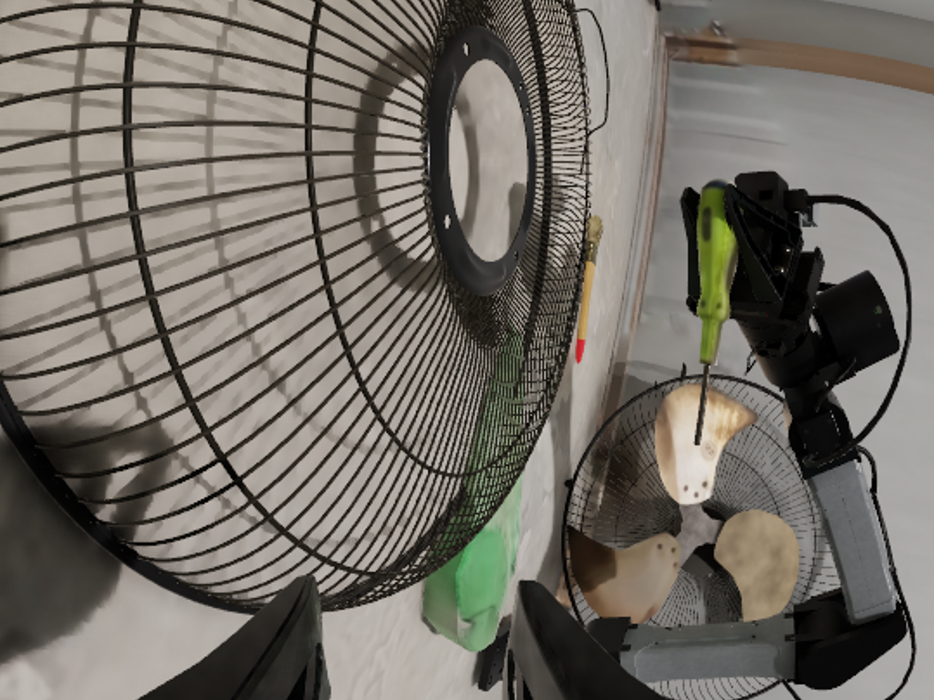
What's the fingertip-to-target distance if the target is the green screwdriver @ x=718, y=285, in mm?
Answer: 326 mm
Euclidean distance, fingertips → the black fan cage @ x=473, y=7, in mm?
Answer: 282 mm
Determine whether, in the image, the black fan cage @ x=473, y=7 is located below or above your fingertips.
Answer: above
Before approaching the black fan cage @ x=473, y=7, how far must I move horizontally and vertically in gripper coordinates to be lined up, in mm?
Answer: right: 26 mm, up: 157 mm
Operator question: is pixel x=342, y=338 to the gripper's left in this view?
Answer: yes
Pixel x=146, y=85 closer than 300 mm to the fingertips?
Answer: yes
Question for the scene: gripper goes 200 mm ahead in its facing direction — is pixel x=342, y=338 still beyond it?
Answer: no
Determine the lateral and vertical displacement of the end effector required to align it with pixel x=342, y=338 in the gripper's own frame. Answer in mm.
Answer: left: 25 mm, up: 16 mm
